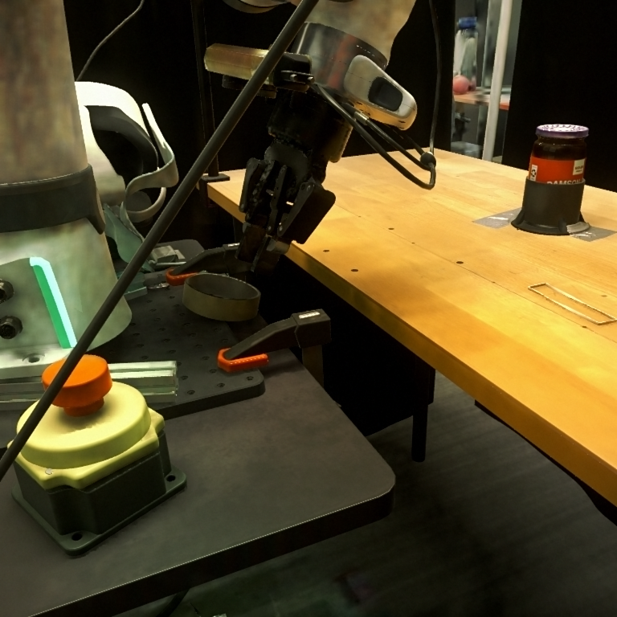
> Quick one: depth of the spot at pixel (x=503, y=187)?
1) 1074 mm
2) 600 mm
3) 1919 mm
1
> What's the distance to the jar lid at pixel (x=547, y=129) from the camera position?
1) 799 mm
2) 389 mm
1
> How far is the hollow ring at pixel (x=217, y=311) from me, looking through this camera?
1) 361 mm
2) 606 mm
2
